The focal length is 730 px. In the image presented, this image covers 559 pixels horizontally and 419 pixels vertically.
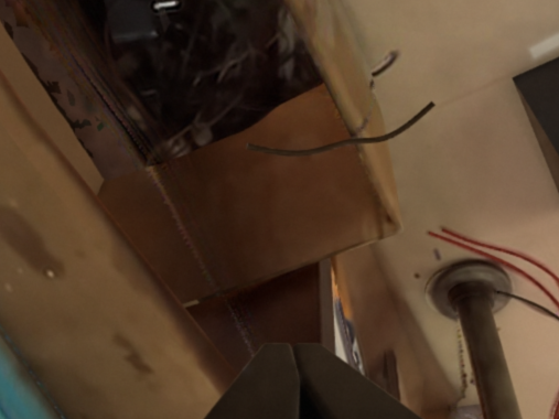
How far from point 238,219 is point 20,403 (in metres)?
0.269

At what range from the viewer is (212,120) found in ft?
1.594

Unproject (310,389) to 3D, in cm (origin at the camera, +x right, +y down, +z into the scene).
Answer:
(0.4, 2.2, 8.9)

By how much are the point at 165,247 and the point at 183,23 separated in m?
0.150

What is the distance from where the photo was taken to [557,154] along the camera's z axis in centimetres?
50.3

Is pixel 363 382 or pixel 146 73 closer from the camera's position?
pixel 363 382

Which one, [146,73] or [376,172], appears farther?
[146,73]

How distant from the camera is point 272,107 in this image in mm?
500

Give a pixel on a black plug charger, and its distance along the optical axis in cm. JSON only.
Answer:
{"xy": [135, 17], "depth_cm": 44.0}

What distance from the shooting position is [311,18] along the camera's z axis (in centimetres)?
37.6

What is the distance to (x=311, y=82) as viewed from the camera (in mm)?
490

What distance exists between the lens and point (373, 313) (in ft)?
2.170

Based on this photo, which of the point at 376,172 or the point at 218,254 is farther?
the point at 218,254

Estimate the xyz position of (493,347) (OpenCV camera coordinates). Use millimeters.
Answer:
(177, 116, 636)

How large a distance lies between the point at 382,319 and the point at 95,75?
1.161 feet

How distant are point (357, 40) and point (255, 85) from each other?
0.133 metres

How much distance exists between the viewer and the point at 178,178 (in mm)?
579

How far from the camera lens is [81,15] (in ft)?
1.507
